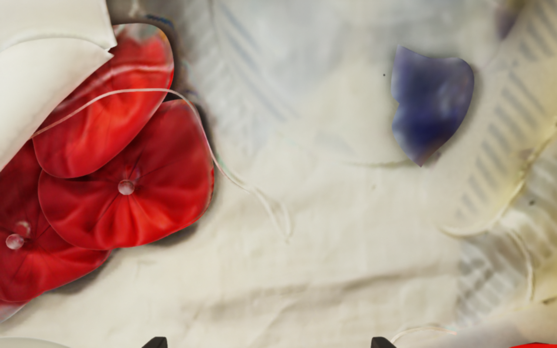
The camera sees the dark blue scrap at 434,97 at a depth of 7 inches.
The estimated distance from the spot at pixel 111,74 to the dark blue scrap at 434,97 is 5 inches.
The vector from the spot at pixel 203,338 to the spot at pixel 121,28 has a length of 5 inches.
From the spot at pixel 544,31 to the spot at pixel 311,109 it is 4 inches.
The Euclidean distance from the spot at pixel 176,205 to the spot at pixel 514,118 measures 6 inches.
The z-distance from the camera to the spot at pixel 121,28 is 6 inches.
